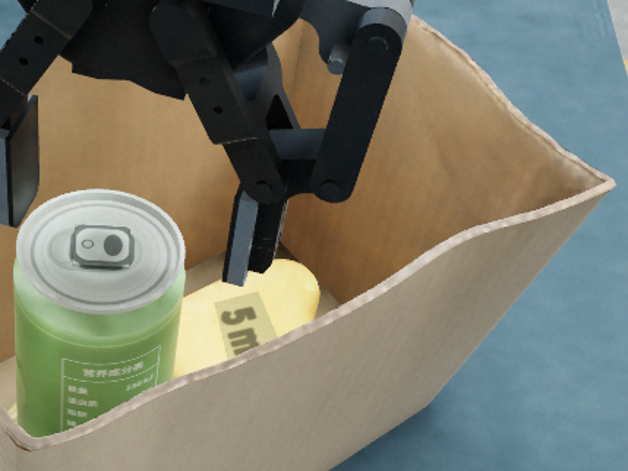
Input: Which one is less deep in the scene, point (508,31) or point (256,460)? Answer in JSON.
Output: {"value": "point (256,460)"}
Input: Tell me the distance from the viewpoint to point (84,360). Use mm. Answer in JSON.
Output: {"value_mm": 379}
Input: What's the camera depth reading for point (275,237)? Use mm. Answer in JSON.
Output: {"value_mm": 353}
Input: Order point (447,166) and point (126,259) by distance to the camera: which is closest? Answer in JSON.
Output: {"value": "point (126,259)"}
Input: Taking depth into account, what's the distance between point (256,460) and point (248,136)? Use mm. Answer in JSON.
Output: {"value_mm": 157}
Input: Please determine how far apart point (275,237) and point (447,166) are. Use mm. Answer in JSON.
Output: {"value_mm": 162}
